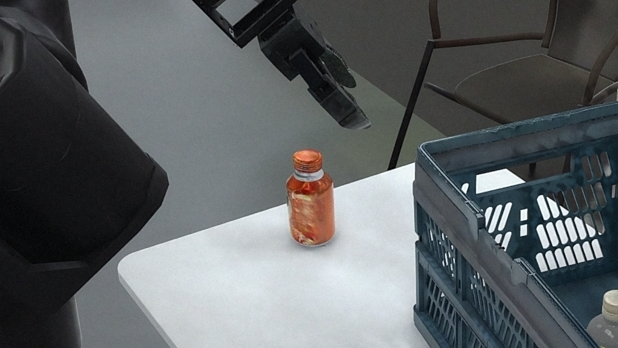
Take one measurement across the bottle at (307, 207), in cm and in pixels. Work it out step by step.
Real size ≈ 6.5 cm
Opposite edges: (287, 208), (334, 206)
Size in pixels = sqrt((334 - 287)^2 + (208 - 206)^2) = 47 px
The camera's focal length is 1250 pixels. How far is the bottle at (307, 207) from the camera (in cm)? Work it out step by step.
Distance from the camera = focal length * real size / size in pixels = 1250 * 6.5 / 47 = 172.9 cm
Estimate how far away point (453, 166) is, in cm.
148.4
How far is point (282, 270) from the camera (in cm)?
169.5
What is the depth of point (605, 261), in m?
1.626
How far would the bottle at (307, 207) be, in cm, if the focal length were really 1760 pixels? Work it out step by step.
Distance from the camera = focal length * real size / size in pixels = 1760 * 6.5 / 47 = 243.4 cm
